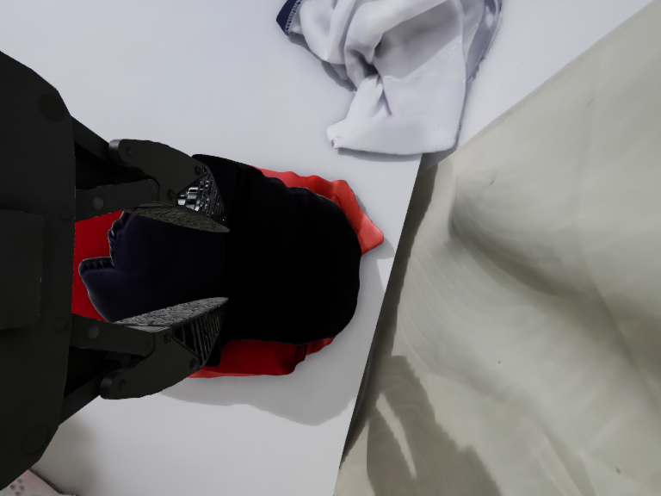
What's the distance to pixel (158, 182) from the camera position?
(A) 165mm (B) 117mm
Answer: (B)
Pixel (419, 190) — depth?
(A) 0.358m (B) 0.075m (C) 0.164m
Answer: (A)
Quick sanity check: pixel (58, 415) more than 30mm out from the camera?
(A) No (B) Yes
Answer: (B)
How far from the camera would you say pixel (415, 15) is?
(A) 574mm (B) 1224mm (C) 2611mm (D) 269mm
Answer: (D)
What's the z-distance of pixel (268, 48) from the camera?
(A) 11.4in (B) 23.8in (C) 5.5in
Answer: (A)
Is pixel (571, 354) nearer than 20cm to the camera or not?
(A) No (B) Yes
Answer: (B)
